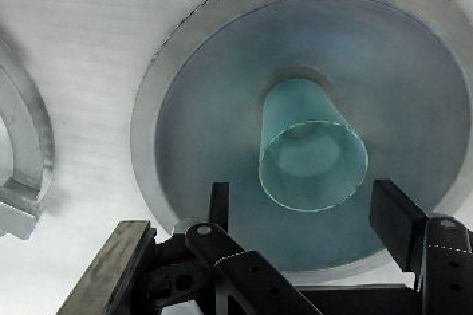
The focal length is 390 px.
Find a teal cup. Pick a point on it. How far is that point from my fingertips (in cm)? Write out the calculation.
Where the fingertips would meet: pixel (297, 195), depth: about 17.4 cm
Teal cup: pixel (292, 134), depth: about 24.1 cm
Ahead = object depth - fingertip depth = 24.1 - 17.4 = 6.7 cm
Right of the fingertips: about 0.7 cm
Down from the fingertips: about -3.4 cm
Total distance = sqrt(ahead^2 + right^2 + down^2) = sqrt(6.7^2 + 0.7^2 + (-3.4)^2) = 7.5 cm
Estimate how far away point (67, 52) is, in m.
0.16
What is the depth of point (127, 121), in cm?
17.4
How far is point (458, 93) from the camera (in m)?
0.17
